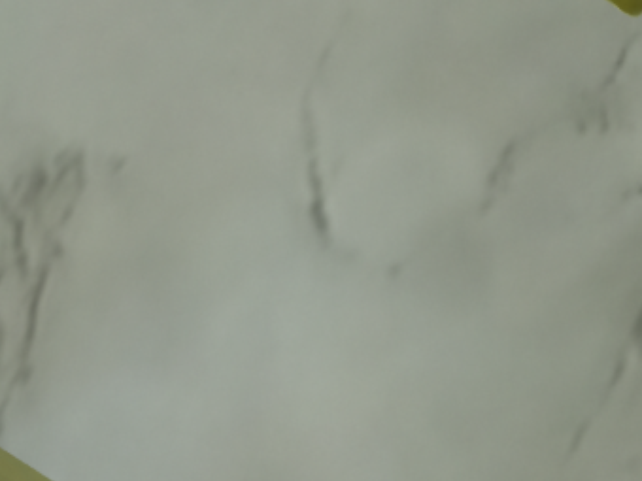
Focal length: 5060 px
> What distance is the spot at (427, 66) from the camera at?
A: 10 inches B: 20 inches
B
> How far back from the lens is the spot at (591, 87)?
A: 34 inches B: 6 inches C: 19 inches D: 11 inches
C
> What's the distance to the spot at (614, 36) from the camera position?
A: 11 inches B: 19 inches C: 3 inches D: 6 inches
B
